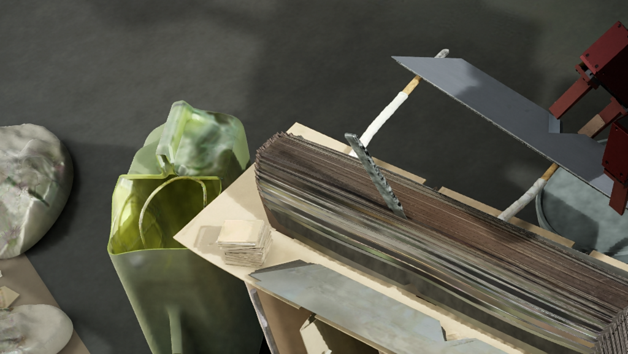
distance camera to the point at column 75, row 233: 3.55 meters
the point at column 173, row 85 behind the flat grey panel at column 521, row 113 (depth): 1.23 meters
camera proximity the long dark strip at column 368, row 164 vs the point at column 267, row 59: the long dark strip at column 368, row 164
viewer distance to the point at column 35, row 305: 3.38 meters
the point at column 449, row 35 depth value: 3.73 meters
